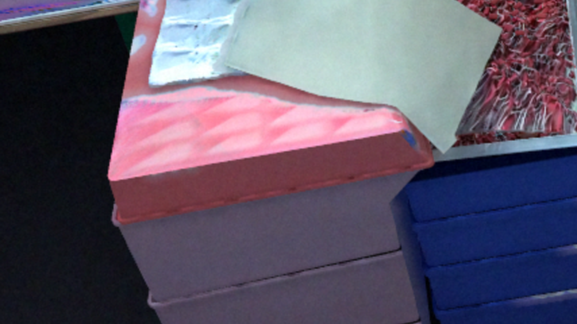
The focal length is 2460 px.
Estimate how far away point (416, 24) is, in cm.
445.3
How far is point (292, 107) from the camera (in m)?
4.317
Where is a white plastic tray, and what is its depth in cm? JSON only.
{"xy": [214, 23], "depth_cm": 443.7}
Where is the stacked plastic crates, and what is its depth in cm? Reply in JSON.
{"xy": [304, 227], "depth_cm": 446.3}
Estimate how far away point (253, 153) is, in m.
4.265
